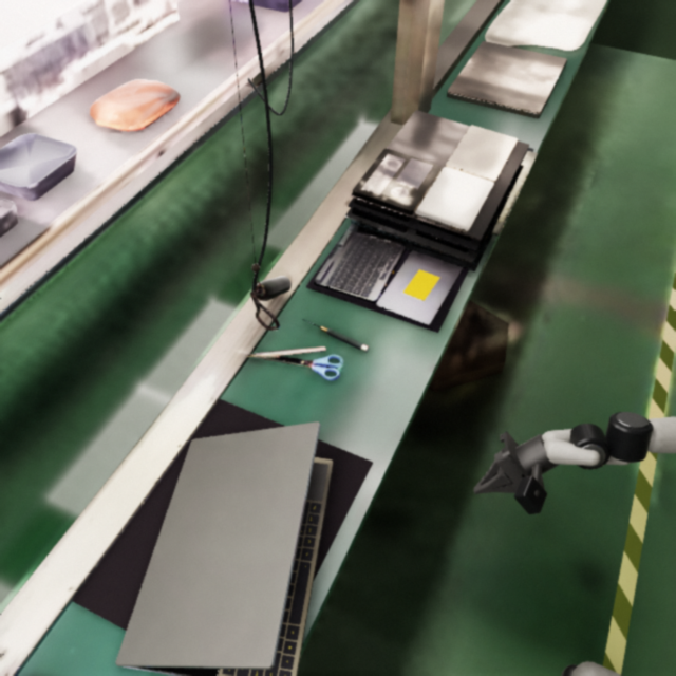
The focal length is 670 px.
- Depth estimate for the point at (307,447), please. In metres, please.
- It's about 1.02 m away.
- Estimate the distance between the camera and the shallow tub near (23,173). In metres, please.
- Close to 0.81 m.
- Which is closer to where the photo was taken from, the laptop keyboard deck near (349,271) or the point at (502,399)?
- It looks like the laptop keyboard deck near (349,271) is nearer.
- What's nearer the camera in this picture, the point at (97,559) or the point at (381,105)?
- the point at (97,559)
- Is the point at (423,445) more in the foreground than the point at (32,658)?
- no
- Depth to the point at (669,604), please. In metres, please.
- Depth: 1.76 m.
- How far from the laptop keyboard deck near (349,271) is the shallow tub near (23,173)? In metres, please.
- 0.75 m
